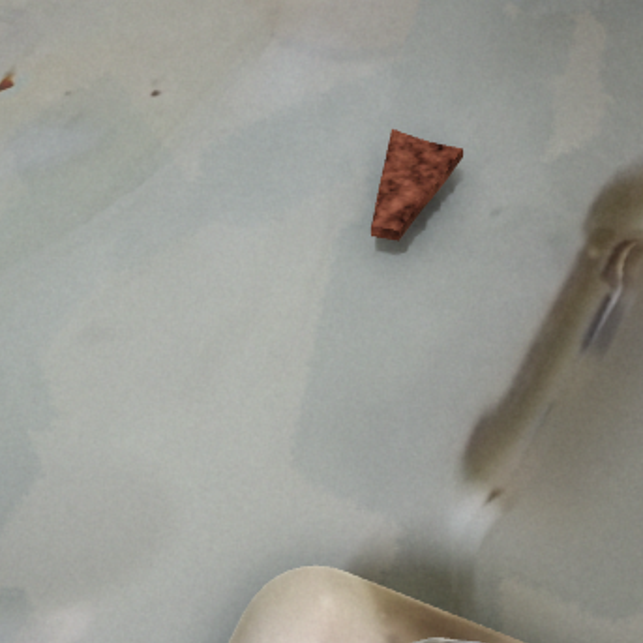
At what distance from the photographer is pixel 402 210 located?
0.163 meters

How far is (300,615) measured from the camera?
0.113 meters

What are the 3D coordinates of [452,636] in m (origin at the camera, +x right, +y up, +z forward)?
(0.014, -0.035, 0.111)

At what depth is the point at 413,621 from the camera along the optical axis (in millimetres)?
112

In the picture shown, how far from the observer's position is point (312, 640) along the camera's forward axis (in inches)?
4.38

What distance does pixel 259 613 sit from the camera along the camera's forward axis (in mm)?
114

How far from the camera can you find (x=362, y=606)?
0.114m

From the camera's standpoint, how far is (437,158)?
0.173 meters

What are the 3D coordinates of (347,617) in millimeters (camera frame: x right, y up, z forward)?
(3, -33, 113)

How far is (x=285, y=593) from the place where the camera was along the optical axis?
11.5 cm

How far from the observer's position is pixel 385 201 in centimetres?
16.5
